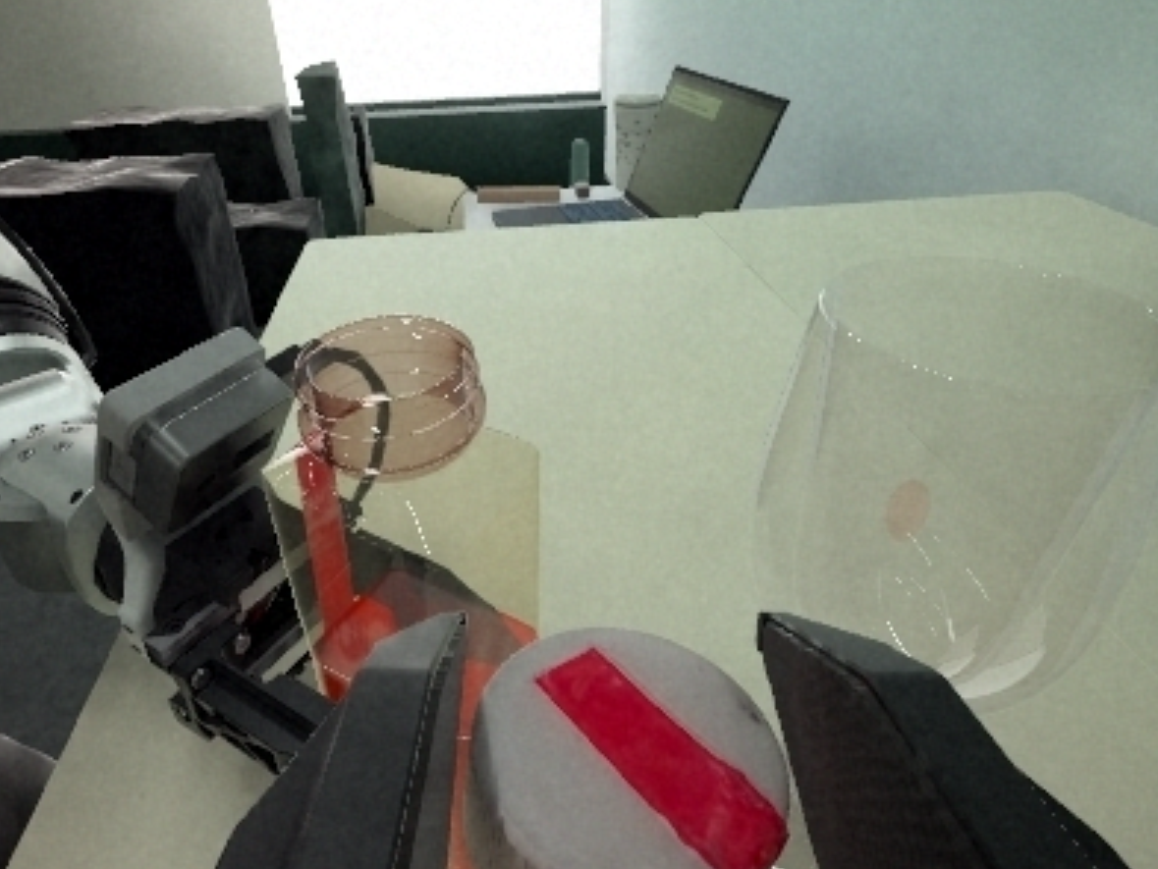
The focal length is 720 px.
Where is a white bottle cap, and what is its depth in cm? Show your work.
Pixel: (596, 814)
Opposite edges: (463, 804), (788, 804)
Size in pixels = 788 - 463 = 325 px
True size ≈ 3.7 cm
Depth = focal length * true size / size in pixels = 720 * 3.7 / 325 = 8.2 cm
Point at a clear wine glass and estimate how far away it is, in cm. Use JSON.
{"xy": [938, 393], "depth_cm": 10.9}
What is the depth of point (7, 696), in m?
1.164
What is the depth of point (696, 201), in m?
1.119
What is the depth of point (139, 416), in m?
0.177
